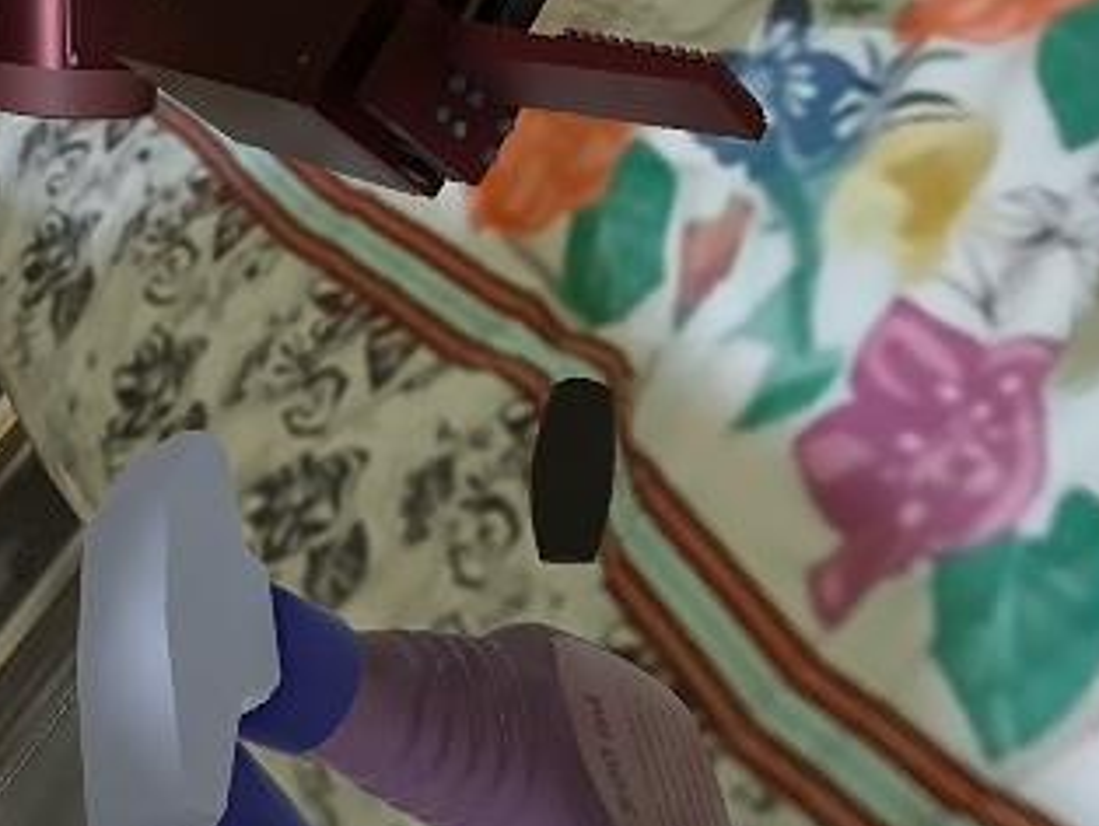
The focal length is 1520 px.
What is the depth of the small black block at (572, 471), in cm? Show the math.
Actual size ~ 6.9 cm
Edges: (572, 378), (572, 563)
Size in the image = 563 - 378 = 185 px
Depth = focal length * actual size / size in the image = 1520 * 6.9 / 185 = 56.7 cm
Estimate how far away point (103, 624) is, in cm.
29.2
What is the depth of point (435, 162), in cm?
34.0
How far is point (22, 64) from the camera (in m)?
0.486
